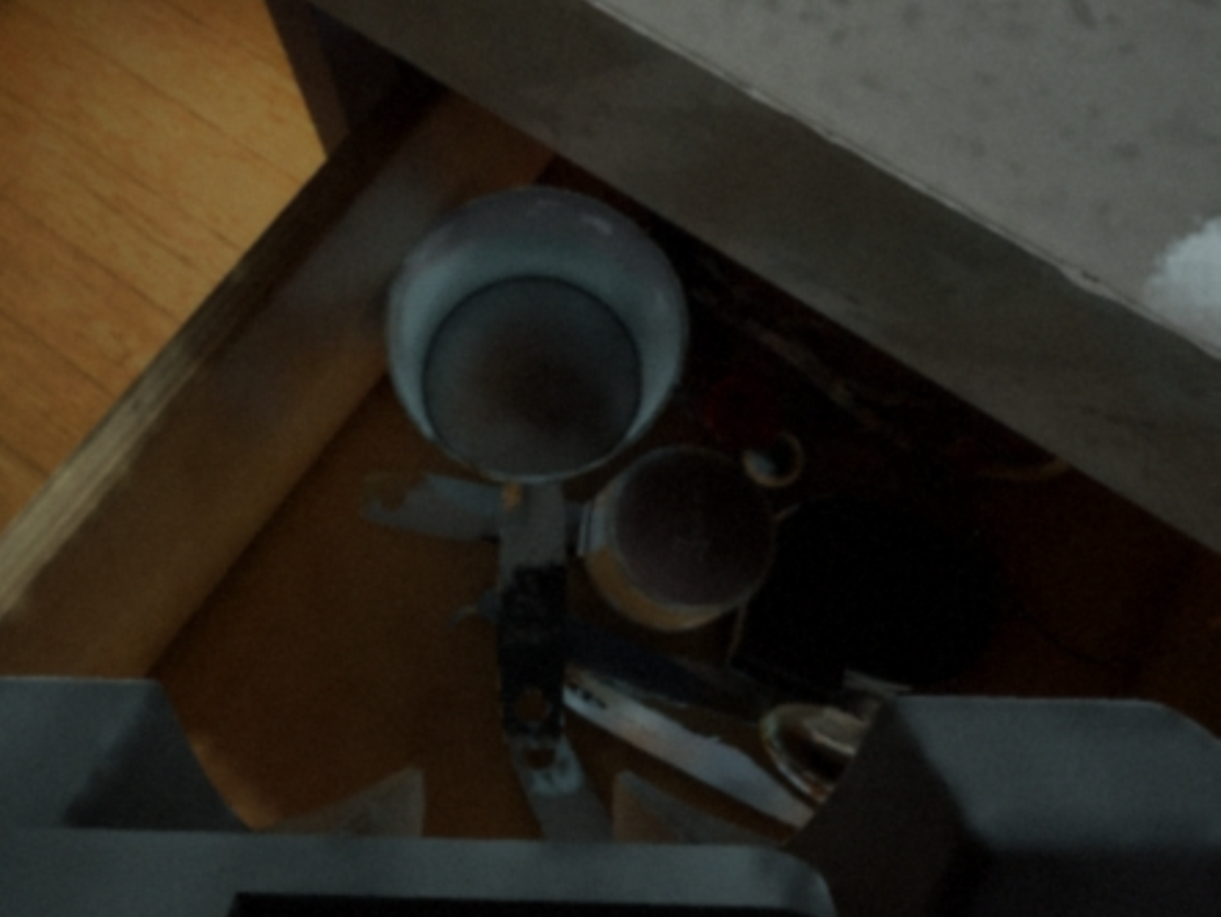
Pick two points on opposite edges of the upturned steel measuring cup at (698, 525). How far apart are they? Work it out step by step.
Physical size ≈ 5.9 cm
Endpoints: (593, 586), (762, 489)
Size in the image = √((762 − 593)² + (586 − 489)²) = 195 px
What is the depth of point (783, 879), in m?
0.036
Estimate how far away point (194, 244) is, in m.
1.107
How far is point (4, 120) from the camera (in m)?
1.164
